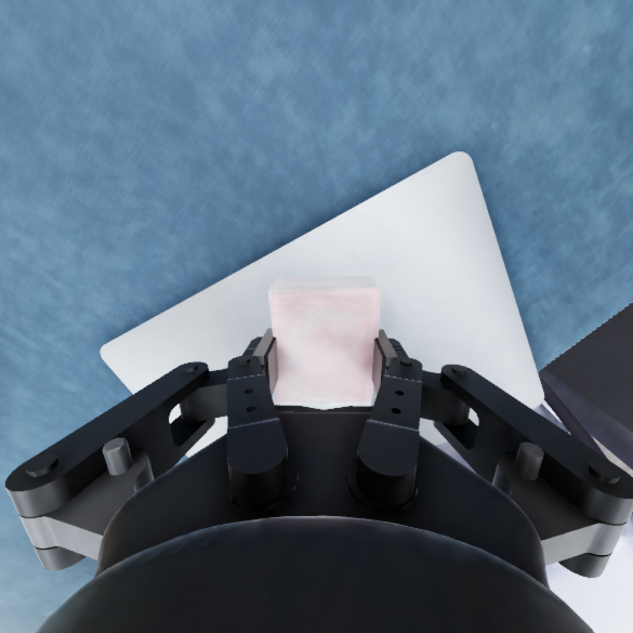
1. I'm trying to figure out if point (x=563, y=563) or point (x=232, y=602) is closer to the camera. Which?
point (x=232, y=602)
2. What's the 3D distance point (x=292, y=412) to point (x=345, y=231)?
0.144 meters
3. What depth would a depth sensor at the camera report for point (x=198, y=366)?
0.111 meters
